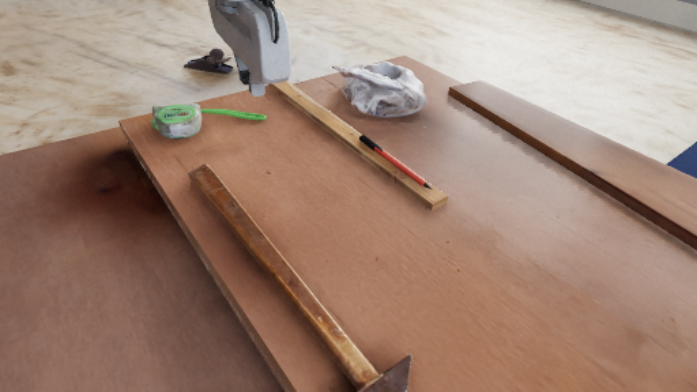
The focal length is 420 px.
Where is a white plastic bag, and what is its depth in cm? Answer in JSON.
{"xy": [394, 82], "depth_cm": 78.7}
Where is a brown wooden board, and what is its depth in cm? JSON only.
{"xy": [650, 195], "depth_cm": 61.7}
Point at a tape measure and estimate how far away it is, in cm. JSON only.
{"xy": [168, 119], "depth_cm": 61.3}
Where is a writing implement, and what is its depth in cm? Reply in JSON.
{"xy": [385, 155], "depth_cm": 59.0}
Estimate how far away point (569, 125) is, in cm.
77.4
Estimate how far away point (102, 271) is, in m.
0.483
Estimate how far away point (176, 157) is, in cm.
59.5
